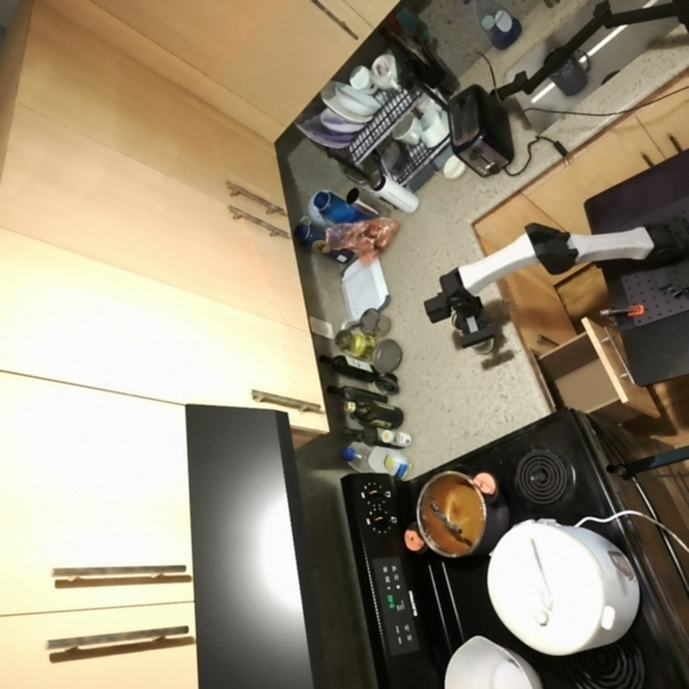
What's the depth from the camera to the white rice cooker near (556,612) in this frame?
about 1.14 m
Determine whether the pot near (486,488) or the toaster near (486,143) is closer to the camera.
the pot
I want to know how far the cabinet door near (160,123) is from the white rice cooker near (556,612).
about 1.54 m
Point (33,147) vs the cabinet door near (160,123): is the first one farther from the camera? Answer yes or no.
no
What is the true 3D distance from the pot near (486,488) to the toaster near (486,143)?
about 1.09 m
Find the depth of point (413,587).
about 1.53 m
